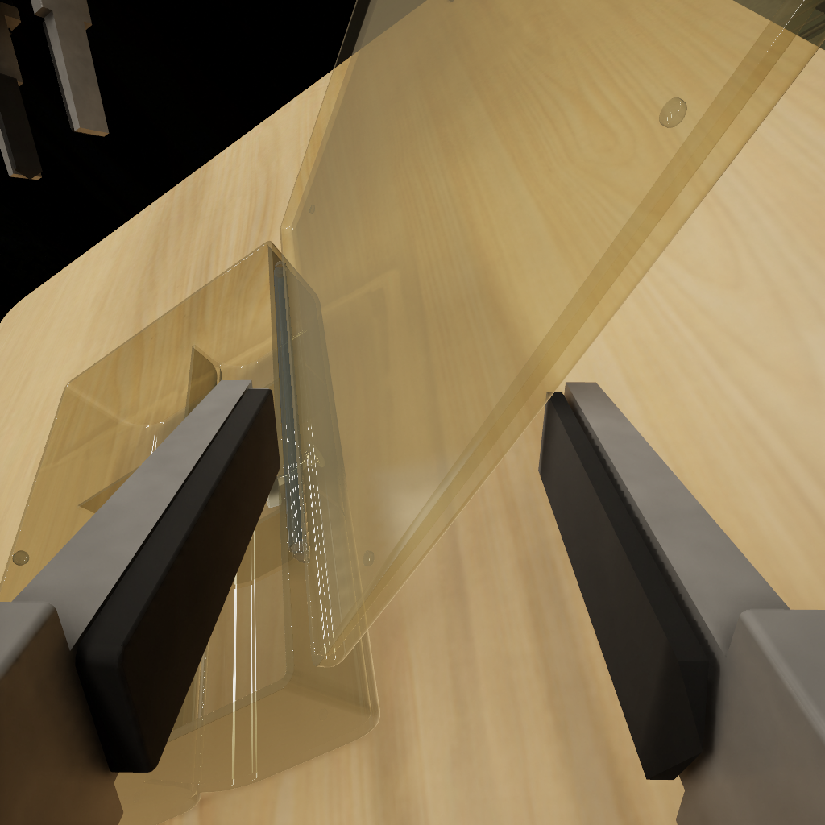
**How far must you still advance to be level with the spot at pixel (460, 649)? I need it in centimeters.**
3.9 centimeters

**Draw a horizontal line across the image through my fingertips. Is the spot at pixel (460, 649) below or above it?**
Below

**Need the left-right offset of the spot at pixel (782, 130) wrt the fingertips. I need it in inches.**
Right by 4.7 inches

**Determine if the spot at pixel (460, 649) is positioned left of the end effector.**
No

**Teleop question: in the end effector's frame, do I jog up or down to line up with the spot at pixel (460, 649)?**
Down

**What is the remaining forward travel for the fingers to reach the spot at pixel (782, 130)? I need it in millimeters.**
141 millimeters

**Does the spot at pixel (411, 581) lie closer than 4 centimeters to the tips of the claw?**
No

